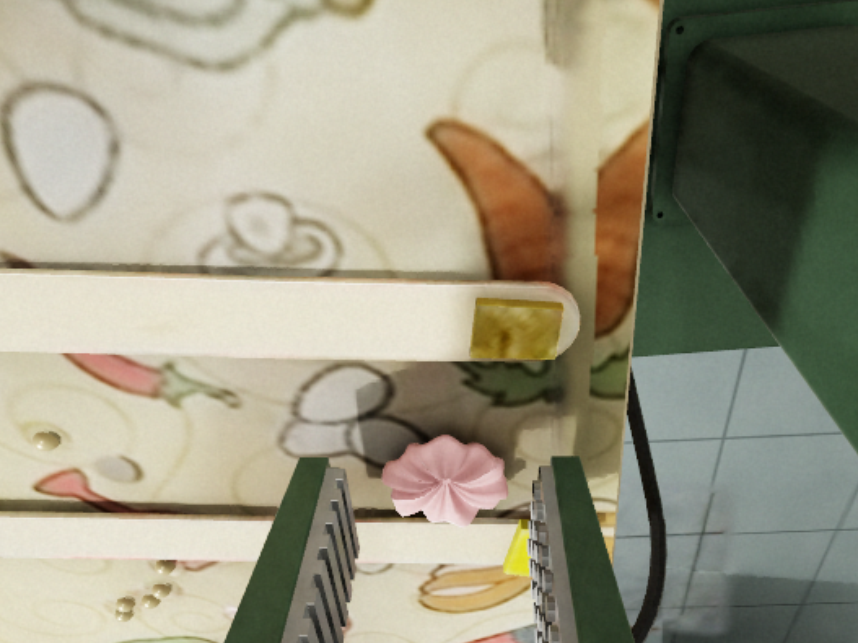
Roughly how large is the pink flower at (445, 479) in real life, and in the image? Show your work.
Real size: about 2.4 cm
Opposite edges: (384, 468), (507, 490)
Apparent size = sqrt((507 - 384)^2 + (490 - 468)^2) = 125 px
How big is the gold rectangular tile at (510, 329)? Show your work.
Real size: about 1.3 cm
Opposite edges: (472, 327), (559, 332)
Apparent size = sqrt((559 - 472)^2 + (332 - 327)^2) = 87 px
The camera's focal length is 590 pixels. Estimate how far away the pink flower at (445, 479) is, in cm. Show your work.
Distance from the camera = focal length * real size / apparent size = 590 * 2.4 / 125 = 11.3 cm
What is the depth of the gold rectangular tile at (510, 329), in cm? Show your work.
Distance from the camera = focal length * real size / apparent size = 590 * 1.3 / 87 = 8.8 cm
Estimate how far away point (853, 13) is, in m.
0.479
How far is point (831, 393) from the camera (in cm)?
31.8
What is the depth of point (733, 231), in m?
0.431
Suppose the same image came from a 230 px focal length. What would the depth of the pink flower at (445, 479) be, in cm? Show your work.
Distance from the camera = focal length * real size / apparent size = 230 * 2.4 / 125 = 4.4 cm
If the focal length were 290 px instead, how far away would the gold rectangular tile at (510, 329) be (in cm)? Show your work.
Distance from the camera = focal length * real size / apparent size = 290 * 1.3 / 87 = 4.3 cm
